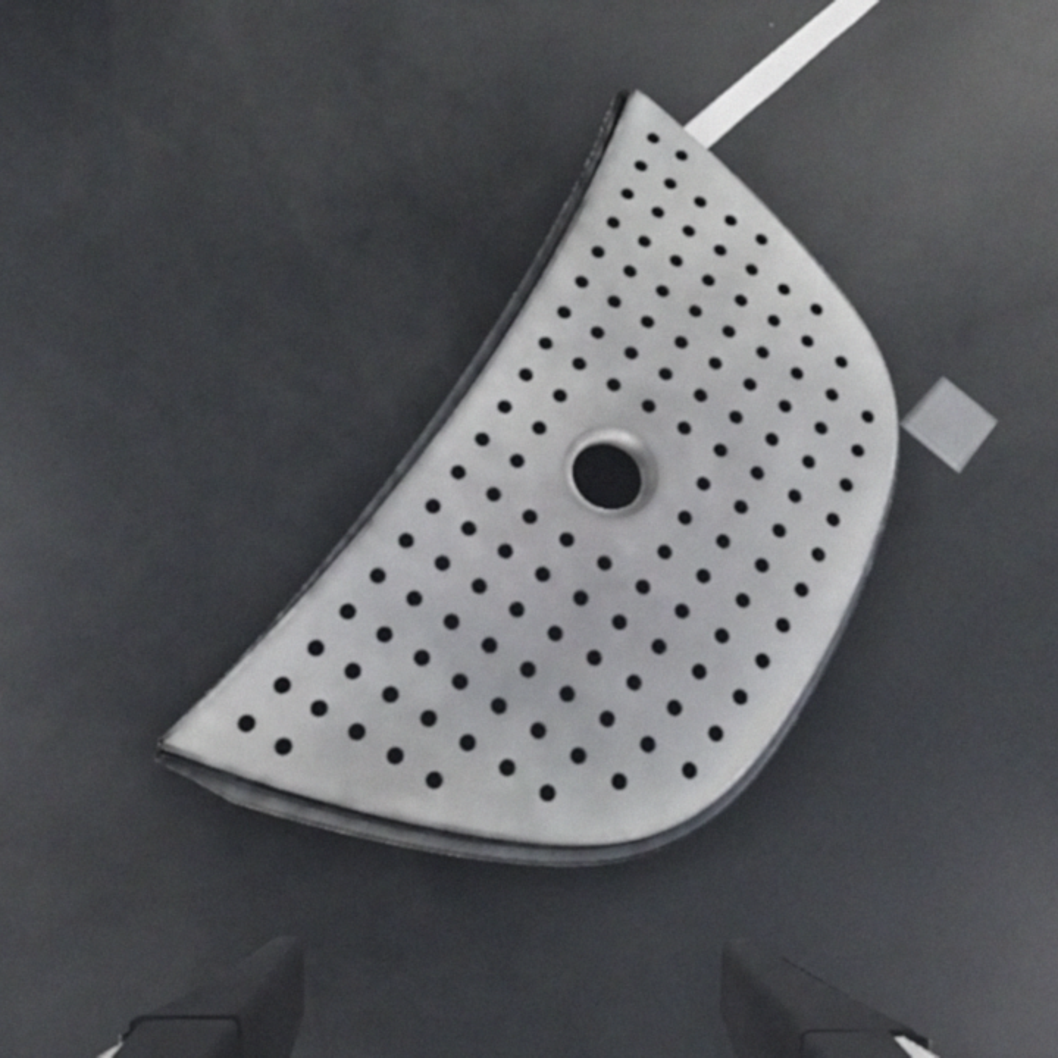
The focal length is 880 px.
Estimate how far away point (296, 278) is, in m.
0.225
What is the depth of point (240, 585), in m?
0.200
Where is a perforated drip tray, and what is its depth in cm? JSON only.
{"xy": [670, 488], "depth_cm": 18.7}
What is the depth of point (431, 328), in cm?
22.6
